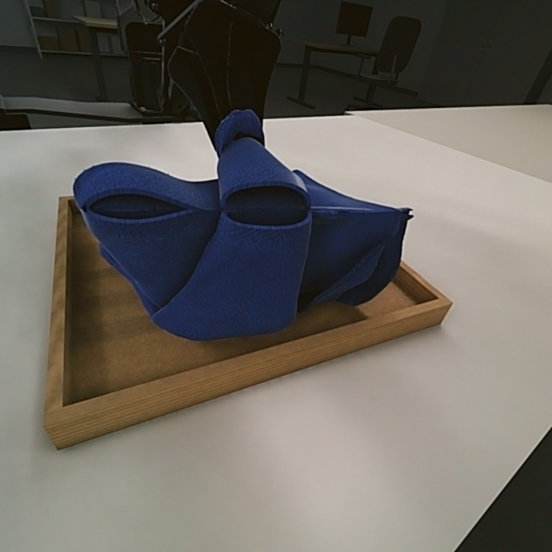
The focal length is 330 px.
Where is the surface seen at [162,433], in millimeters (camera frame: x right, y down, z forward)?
(-65, 90, 191)

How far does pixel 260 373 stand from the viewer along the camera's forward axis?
0.711ft

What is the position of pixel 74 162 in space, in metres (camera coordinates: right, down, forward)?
(-0.287, -0.161, 0.472)

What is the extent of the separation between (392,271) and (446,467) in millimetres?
131

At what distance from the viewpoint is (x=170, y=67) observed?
0.666ft

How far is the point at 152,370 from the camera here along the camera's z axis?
0.700ft

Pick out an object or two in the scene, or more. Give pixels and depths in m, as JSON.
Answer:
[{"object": "blue towel", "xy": [246, 263], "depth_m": 0.165}, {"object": "wooden tray wall", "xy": [61, 394], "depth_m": 0.176}]

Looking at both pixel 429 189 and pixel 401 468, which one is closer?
pixel 401 468

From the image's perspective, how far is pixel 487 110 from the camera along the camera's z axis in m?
1.32

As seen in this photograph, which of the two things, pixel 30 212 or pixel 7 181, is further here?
pixel 7 181

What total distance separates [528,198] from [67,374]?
696 mm

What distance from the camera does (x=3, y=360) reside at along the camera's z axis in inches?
8.50

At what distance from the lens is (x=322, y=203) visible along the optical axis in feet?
0.68

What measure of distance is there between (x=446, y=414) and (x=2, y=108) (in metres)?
0.77

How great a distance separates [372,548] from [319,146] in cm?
64.3

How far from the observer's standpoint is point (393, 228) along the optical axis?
0.21m

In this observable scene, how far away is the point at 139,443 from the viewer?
185mm
